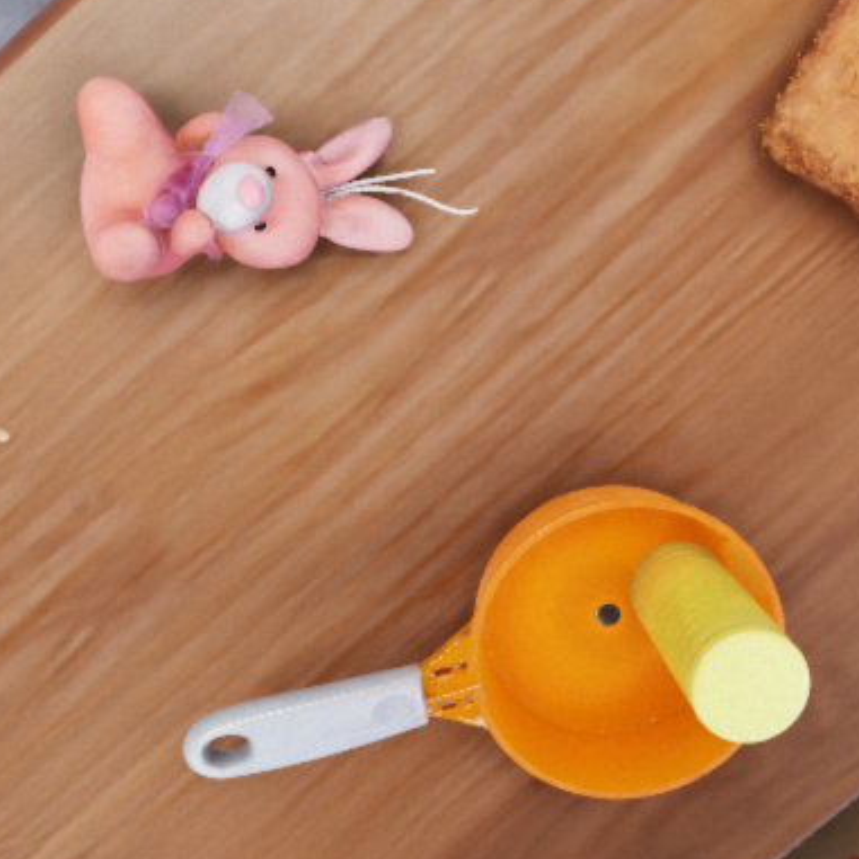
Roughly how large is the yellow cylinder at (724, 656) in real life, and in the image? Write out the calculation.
Real size ≈ 6.3 cm
Edges: (640, 560), (786, 727)
Size in pixels = sqrt((786 - 640)^2 + (727 - 560)^2) = 222 px
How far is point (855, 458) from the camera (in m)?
0.295
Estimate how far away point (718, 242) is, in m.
0.282
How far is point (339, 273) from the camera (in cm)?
27.7
